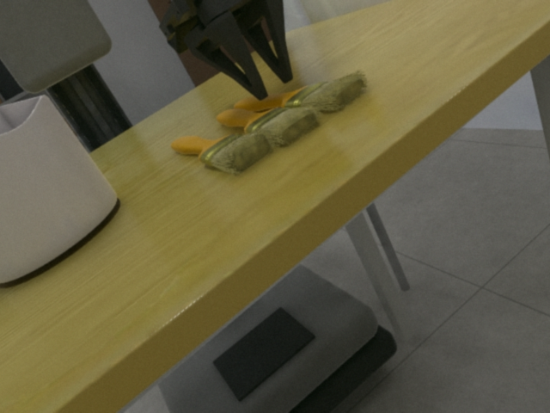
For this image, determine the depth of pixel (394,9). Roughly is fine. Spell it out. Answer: fifty-five centimetres
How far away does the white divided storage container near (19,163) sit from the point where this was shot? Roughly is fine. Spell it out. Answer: thirty-one centimetres
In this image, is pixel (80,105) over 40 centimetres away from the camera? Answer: yes
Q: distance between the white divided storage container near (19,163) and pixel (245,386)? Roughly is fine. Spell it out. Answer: seventy-one centimetres
